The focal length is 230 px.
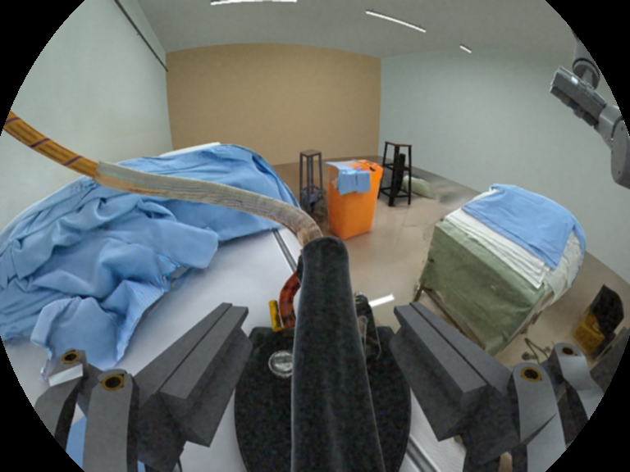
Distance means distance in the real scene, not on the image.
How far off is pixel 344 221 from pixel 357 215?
0.14m

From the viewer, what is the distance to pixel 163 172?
316 mm

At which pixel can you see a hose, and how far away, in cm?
(93,169), 11.7 cm

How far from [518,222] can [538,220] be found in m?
0.11

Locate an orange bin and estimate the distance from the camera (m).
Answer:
(347,200), 1.798 m

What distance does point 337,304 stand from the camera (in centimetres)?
9.8

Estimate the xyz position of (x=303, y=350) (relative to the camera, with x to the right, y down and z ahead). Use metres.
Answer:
(-0.005, 0.045, 0.081)

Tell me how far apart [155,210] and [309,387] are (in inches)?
11.95

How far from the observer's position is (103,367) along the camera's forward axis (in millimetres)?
134

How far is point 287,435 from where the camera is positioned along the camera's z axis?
10.4 centimetres

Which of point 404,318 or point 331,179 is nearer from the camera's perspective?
point 404,318

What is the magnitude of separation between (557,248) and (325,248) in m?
1.07

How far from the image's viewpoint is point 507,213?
2.637 feet

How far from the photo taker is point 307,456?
0.04m

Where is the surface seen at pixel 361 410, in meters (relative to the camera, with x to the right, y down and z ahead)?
(0.015, 0.056, 0.057)

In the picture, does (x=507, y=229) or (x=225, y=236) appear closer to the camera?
(x=225, y=236)

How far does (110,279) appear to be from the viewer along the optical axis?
0.19m

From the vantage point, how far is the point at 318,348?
78 mm

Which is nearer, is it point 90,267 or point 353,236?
point 90,267
